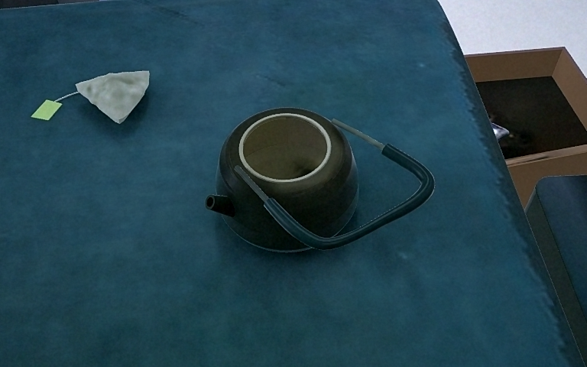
### What is the range offset of the spot at pixel <245, 14> behind the spot at pixel <381, 326>?
A: 0.392 metres
B: 0.268 metres
C: 0.574 metres
D: 0.183 metres
D

### What is the range offset of the tea bag located at <132, 85> behind the spot at pixel <506, 336>?
A: 0.109 metres
B: 0.234 metres
C: 0.502 metres
D: 0.051 metres
A

### Length of the straight line joining the tea bag located at <132, 85> and the spot at pixel <322, 317>?
A: 0.228 metres
B: 0.117 metres
A

